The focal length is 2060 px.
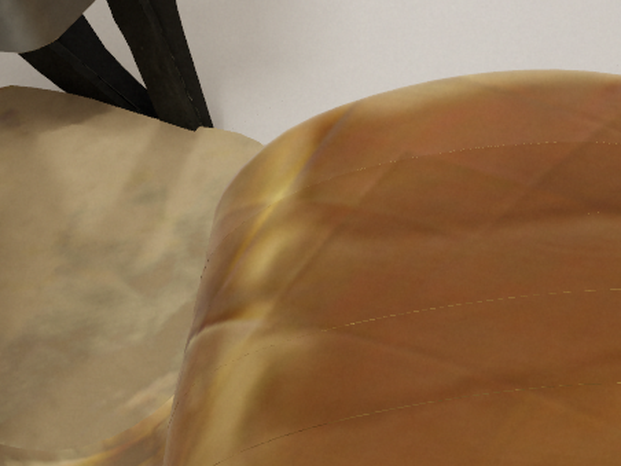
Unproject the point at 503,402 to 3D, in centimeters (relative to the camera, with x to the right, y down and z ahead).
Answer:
(2.8, 2.5, 30.2)

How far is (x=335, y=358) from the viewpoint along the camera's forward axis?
1.045 feet

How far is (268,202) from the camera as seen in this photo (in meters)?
0.362

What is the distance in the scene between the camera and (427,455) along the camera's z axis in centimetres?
29.8

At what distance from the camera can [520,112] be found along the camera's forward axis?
358 mm

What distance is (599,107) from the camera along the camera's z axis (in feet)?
1.176

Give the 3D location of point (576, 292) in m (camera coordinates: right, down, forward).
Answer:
(0.041, 0.009, 0.318)

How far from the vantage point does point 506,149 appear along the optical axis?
1.150 feet

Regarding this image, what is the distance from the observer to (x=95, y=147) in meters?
0.458

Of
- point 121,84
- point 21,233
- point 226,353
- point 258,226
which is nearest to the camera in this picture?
point 226,353

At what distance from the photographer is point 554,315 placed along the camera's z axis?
314 millimetres

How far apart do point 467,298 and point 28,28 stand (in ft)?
0.283

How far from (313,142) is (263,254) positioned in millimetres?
29

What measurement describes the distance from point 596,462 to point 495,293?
39mm

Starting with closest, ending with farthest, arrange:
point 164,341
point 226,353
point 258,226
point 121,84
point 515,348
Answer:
point 515,348 < point 226,353 < point 258,226 < point 164,341 < point 121,84

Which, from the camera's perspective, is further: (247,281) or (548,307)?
(247,281)

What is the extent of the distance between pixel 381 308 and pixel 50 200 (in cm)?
14.1

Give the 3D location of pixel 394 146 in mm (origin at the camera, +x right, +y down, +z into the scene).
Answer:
(15, -15, 358)

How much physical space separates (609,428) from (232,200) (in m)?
0.103

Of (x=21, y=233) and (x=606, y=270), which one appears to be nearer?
(x=606, y=270)

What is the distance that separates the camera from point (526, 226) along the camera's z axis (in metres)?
0.333
